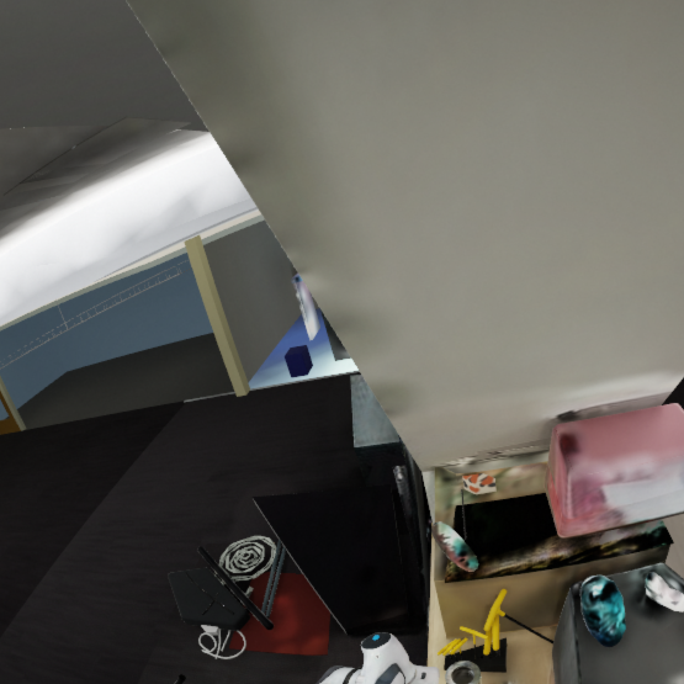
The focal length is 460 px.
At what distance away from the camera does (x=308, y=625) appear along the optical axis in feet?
7.566

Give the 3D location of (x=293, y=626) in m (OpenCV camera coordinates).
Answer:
(-0.302, 1.673, 2.318)

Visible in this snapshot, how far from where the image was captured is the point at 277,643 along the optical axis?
7.268ft

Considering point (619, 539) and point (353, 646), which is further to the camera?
point (353, 646)

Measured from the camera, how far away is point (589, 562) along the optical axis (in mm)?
993

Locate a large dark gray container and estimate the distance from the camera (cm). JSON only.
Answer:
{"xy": [653, 668], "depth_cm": 67.9}

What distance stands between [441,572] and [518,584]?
0.221 metres

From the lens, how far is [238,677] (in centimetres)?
203.3

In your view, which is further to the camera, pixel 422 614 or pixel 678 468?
pixel 422 614

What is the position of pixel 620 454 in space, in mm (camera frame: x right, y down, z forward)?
(715, 274, 992)

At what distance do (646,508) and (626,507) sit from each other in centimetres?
6.8

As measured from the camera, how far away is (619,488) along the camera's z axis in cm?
97.0

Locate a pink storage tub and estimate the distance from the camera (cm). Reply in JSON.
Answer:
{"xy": [611, 482], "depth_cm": 96.6}

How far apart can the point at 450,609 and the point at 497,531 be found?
10.62 inches

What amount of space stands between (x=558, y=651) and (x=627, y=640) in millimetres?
222

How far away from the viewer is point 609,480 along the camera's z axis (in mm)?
964

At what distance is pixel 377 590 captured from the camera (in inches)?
93.46

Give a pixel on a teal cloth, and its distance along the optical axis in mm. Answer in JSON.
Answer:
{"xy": [604, 599], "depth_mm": 833}

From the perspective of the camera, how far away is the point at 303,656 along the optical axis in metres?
2.107

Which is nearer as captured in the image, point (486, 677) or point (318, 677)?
point (486, 677)
